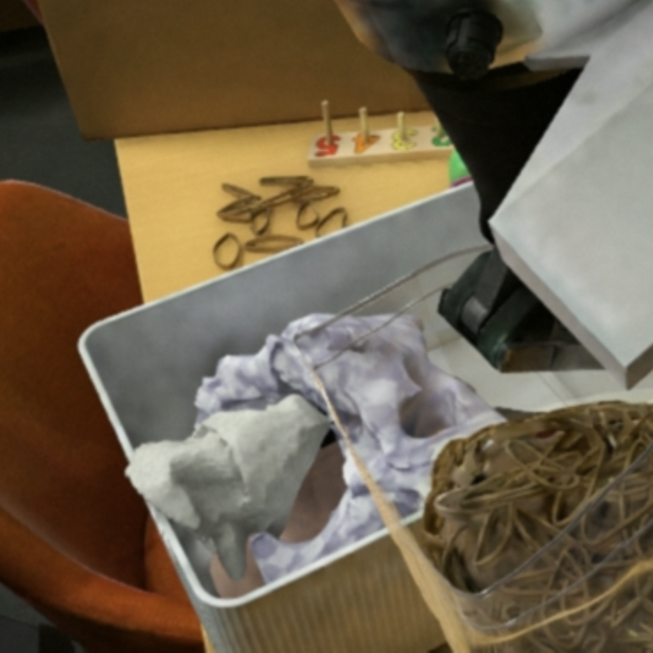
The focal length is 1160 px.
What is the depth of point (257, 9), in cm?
127.3
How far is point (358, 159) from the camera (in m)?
1.288
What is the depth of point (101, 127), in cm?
136.7
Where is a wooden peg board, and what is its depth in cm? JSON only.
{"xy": [344, 150], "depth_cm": 129.5}
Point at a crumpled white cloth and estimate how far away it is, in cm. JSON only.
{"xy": [231, 497], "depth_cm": 73.2}
